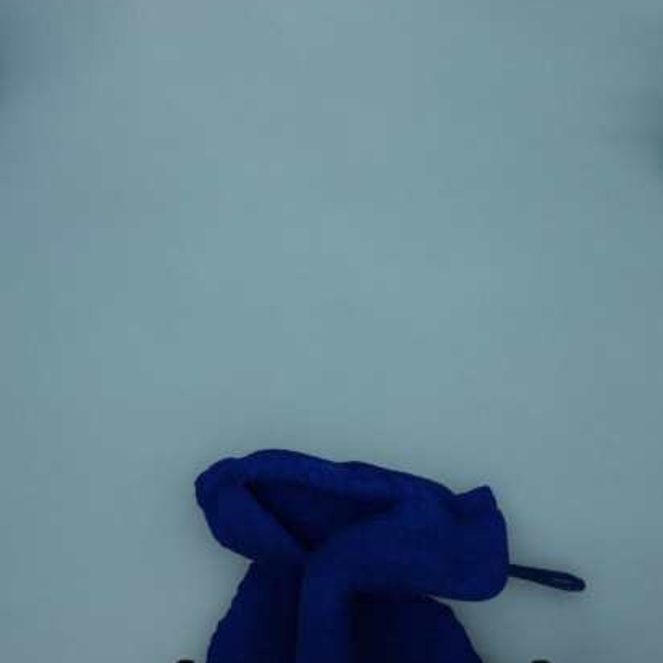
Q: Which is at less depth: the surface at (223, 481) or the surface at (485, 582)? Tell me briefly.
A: The surface at (485, 582), I think.
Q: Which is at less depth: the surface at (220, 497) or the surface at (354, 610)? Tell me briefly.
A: The surface at (354, 610), I think.
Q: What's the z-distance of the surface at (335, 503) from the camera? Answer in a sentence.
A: It's 169 mm away.
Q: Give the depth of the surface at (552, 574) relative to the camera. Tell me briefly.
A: 172 mm, roughly.
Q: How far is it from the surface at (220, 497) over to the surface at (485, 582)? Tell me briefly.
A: Best guess: 98 mm.
